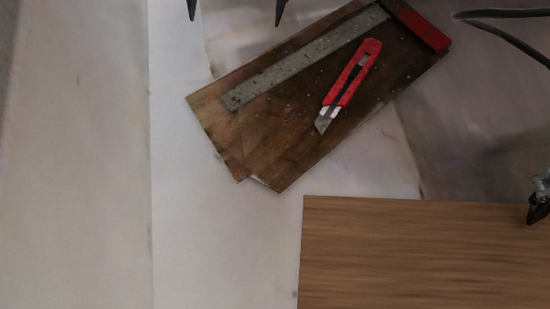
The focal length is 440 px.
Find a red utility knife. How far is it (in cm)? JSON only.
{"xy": [369, 47], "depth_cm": 59.5}
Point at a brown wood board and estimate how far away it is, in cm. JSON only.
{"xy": [288, 108], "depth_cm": 57.3}
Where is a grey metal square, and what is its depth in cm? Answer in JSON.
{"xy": [367, 21], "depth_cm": 62.7}
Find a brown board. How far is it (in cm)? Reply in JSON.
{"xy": [224, 142], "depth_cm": 56.1}
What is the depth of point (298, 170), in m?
0.530
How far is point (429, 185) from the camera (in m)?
0.510
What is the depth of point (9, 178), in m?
0.266
